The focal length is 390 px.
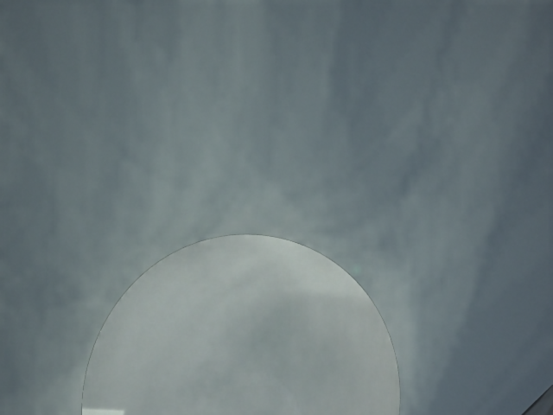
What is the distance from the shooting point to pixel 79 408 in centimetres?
9.7

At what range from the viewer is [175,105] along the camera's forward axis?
76mm

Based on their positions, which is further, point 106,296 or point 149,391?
point 149,391

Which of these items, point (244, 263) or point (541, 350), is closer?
point (541, 350)

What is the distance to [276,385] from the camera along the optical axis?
143 millimetres

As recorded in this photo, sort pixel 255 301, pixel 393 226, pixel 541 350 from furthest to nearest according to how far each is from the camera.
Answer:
pixel 255 301
pixel 393 226
pixel 541 350

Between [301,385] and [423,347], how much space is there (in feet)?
0.260

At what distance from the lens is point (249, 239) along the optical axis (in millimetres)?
178

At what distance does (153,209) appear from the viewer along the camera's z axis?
0.329 ft

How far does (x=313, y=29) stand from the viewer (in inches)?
2.38

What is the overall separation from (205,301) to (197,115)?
100mm

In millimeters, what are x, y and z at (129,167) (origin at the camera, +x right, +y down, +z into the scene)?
(-31, -9, 83)

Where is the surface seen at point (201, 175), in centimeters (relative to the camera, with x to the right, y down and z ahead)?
(-1.9, -0.8, 9.7)

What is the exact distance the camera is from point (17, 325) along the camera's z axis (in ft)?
0.224

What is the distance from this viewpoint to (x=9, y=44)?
5.1 cm

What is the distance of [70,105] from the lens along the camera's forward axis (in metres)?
0.064

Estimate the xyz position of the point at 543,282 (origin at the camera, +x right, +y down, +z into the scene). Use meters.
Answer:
(0.019, 0.005, 0.028)

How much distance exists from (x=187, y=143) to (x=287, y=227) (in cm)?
4.6

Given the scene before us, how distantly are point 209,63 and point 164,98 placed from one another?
0.011 metres

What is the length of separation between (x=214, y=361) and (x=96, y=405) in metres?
0.043

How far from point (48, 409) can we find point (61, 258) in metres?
0.029

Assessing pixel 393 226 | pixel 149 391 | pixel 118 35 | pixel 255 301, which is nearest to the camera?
pixel 118 35

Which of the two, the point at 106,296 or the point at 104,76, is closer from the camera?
the point at 104,76
